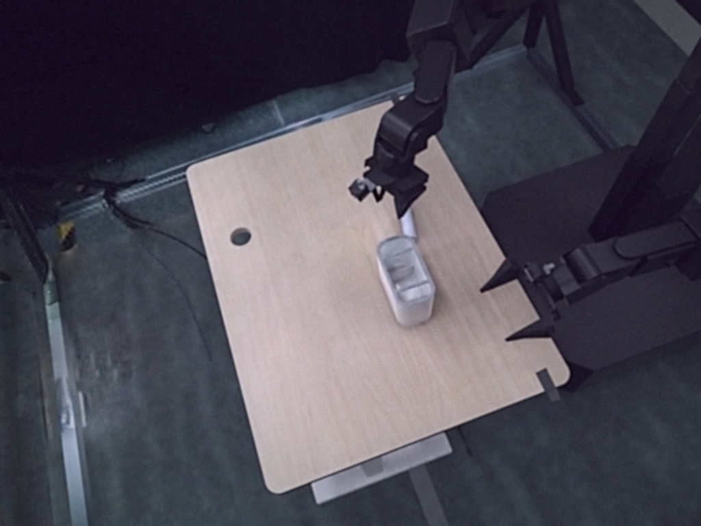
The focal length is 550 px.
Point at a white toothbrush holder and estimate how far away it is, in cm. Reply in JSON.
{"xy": [415, 279], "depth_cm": 114.8}
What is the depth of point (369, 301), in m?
1.139
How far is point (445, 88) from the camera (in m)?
0.896
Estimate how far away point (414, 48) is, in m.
0.969
